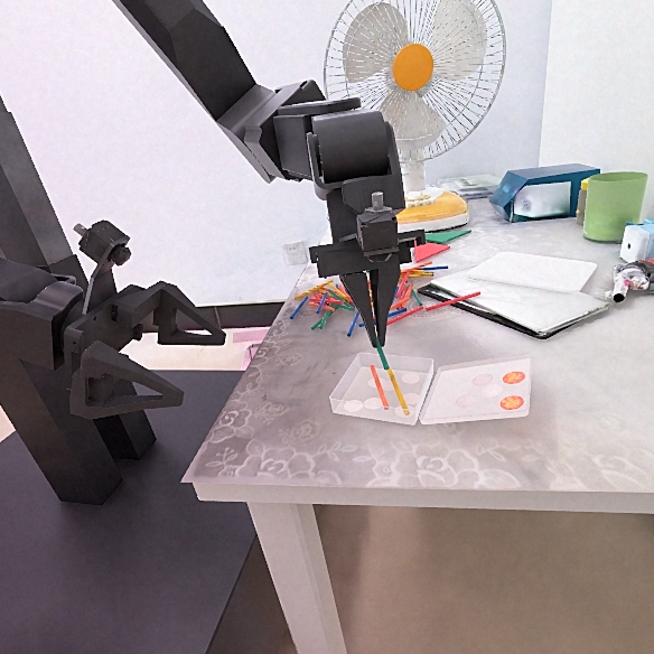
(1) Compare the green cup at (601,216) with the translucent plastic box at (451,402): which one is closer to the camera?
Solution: translucent plastic box
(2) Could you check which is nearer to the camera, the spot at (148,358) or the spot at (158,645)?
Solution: spot at (158,645)
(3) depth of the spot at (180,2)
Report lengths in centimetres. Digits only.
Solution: 52.6
